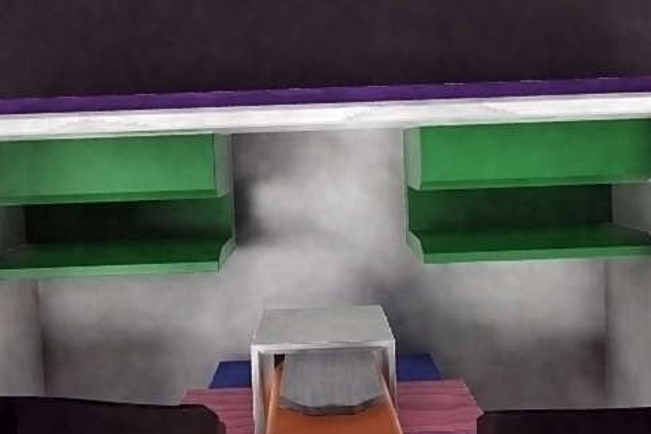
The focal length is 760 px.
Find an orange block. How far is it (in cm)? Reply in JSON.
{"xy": [342, 410], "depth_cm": 12.4}
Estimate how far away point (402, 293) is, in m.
0.21
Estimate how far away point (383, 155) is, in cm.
21.3
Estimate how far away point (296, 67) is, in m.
0.22
